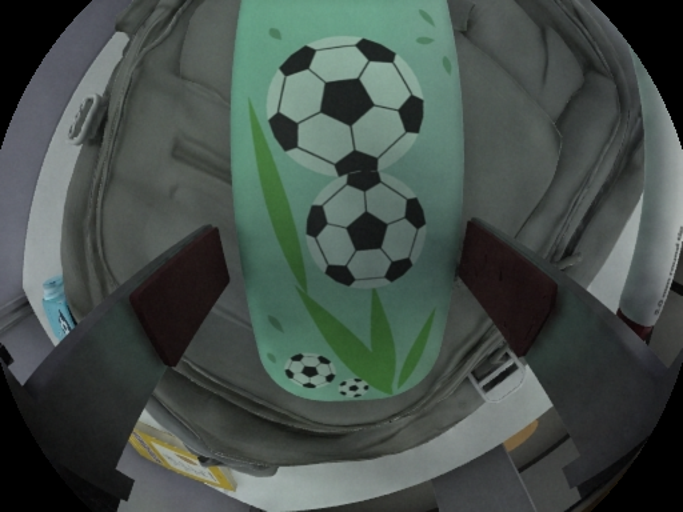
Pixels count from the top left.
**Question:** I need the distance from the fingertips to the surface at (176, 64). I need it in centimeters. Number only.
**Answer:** 13.3

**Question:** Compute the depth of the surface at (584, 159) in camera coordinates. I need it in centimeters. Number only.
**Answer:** 8.6

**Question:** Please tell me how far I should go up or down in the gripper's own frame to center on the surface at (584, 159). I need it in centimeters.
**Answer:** up: 4.7

